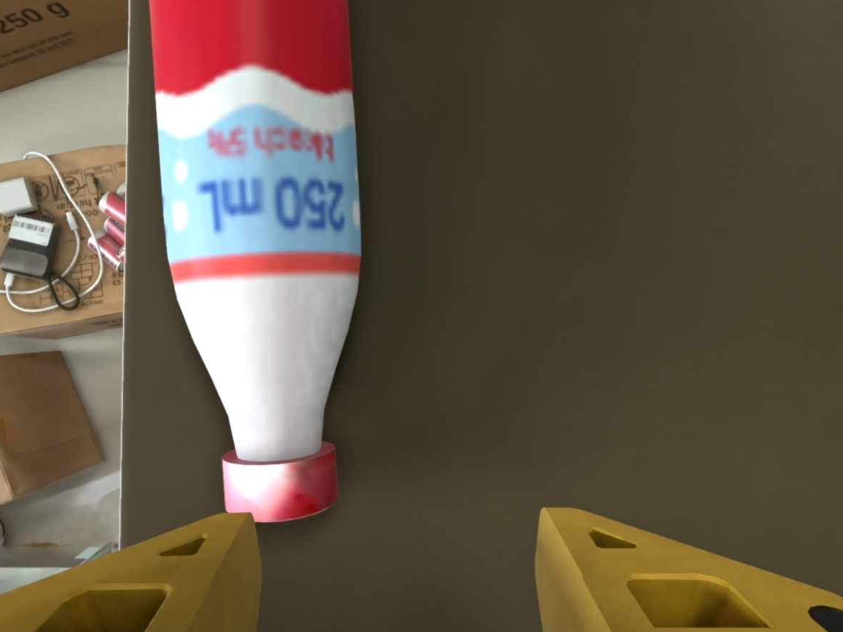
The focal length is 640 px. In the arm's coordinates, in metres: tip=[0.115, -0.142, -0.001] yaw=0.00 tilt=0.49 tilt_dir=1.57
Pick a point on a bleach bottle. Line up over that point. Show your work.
Bleach bottle: pixel (247, 319)
Spot straight below the gripper: (395, 433)
Offset right in the picture ≈ -0.031 m
Offset up in the picture ≈ 0.031 m
Picture right, in the arm's axes = (cos(yaw), sin(yaw)) = (cos(0.00), sin(0.00)) = (1.000, 0.000)
Picture up, in the arm's axes = (-sin(yaw), cos(yaw)) = (0.000, 1.000)
Move = offset right × picture right + offset up × picture up = -0.031 × (1.000, 0.000) + 0.031 × (0.000, 1.000) = (-0.031, 0.031) m
New position = tip + move = (0.115, -0.142) + (-0.031, 0.031) = (0.084, -0.111) m
Distance to move = √((-0.031)² + 0.031²) = 0.044 m
Lined up to begin with (within 0.02 m)? 0.044 ≥ 0.02, so no
